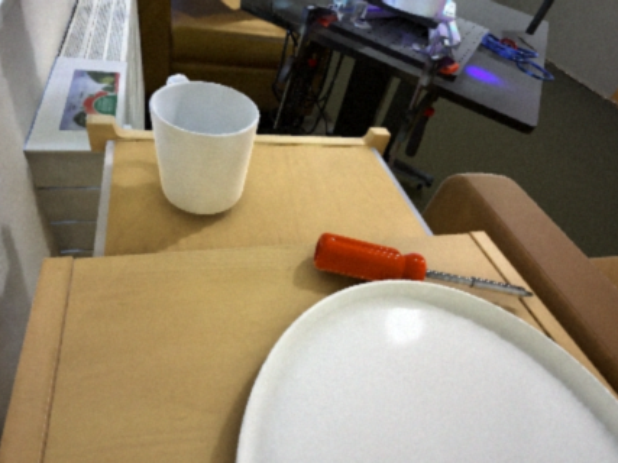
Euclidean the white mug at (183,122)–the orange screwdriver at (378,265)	23.5 centimeters
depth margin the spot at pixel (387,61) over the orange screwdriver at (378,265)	38.7 centimeters
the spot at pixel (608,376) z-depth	36.6 centimeters
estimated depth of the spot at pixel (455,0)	122.2 centimeters
